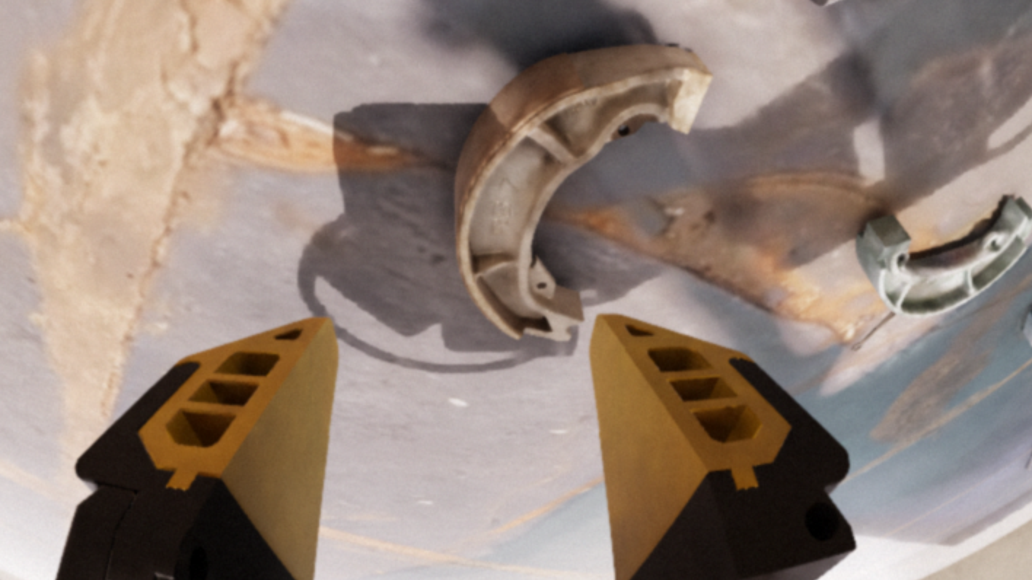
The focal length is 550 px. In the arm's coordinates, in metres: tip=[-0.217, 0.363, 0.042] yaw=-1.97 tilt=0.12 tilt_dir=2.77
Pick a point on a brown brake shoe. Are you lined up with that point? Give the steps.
Brown brake shoe: pixel (512, 182)
Where the gripper would land: (465, 199)
Offset right in the picture ≈ 0.015 m
Offset up in the picture ≈ -0.001 m
Picture right, in the arm's axes = (cos(yaw), sin(yaw)) = (cos(-1.97), sin(-1.97)) = (-0.389, -0.921)
Picture up, in the arm's axes = (-sin(yaw), cos(yaw)) = (0.921, -0.389)
Move = offset right · picture right + offset up · picture up = 0.015 · (-0.389, -0.921) + (-0.001) · (0.921, -0.389) = (-0.007, -0.013) m
Target = tip + move = (-0.217, 0.363) + (-0.007, -0.013) = (-0.224, 0.350) m
Length of the move = √((-0.007)² + (-0.013)²) = 0.015 m
Lined up (within 0.02 m)? 0.015 < 0.02, so yes
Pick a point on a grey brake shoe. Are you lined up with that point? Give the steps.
Grey brake shoe: pixel (889, 271)
Where the gripper would land: (465, 199)
Offset right in the picture ≈ 0.198 m
Offset up in the picture ≈ -0.046 m
Picture right, in the arm's axes = (cos(yaw), sin(yaw)) = (cos(-1.97), sin(-1.97)) = (-0.389, -0.921)
Picture up, in the arm's axes = (-sin(yaw), cos(yaw)) = (0.921, -0.389)
Move = offset right · picture right + offset up · picture up = 0.198 · (-0.389, -0.921) + (-0.046) · (0.921, -0.389) = (-0.119, -0.164) m
Target = tip + move = (-0.217, 0.363) + (-0.119, -0.164) = (-0.336, 0.199) m
Length of the move = √((-0.119)² + (-0.164)²) = 0.203 m
Lined up (within 0.02 m)? 0.203 ≥ 0.02, so no
